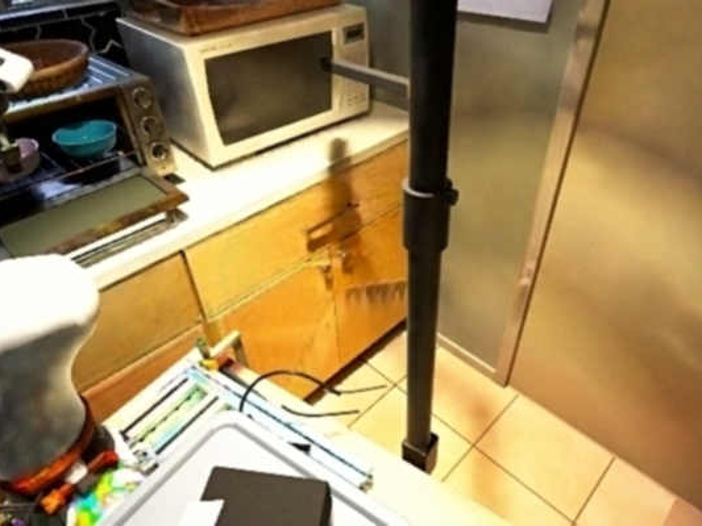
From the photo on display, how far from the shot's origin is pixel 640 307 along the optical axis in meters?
1.23

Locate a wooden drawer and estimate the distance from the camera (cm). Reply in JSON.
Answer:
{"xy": [294, 218], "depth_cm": 122.4}

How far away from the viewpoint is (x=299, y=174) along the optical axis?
119.9 centimetres

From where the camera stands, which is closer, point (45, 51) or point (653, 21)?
point (653, 21)

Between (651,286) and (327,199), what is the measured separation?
0.86 metres

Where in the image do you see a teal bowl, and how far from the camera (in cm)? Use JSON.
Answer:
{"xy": [102, 136], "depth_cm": 103.8}

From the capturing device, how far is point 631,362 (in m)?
1.33

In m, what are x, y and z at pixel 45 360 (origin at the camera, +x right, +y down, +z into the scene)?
(-0.302, 0.097, 0.481)

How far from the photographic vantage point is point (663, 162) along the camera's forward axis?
1.03m

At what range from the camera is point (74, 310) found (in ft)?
1.56

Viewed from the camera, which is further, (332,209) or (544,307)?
(544,307)

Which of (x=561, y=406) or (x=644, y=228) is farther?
(x=561, y=406)

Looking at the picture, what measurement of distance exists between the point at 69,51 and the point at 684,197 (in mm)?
1384

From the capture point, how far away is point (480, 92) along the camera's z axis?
1273 mm

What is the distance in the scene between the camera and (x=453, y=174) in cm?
147.5

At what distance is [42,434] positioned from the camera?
1.725ft

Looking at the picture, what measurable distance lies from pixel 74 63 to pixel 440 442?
4.826 ft

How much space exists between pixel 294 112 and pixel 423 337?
2.894 ft

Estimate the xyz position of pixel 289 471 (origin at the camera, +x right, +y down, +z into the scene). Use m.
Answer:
(-0.070, 0.237, 0.543)
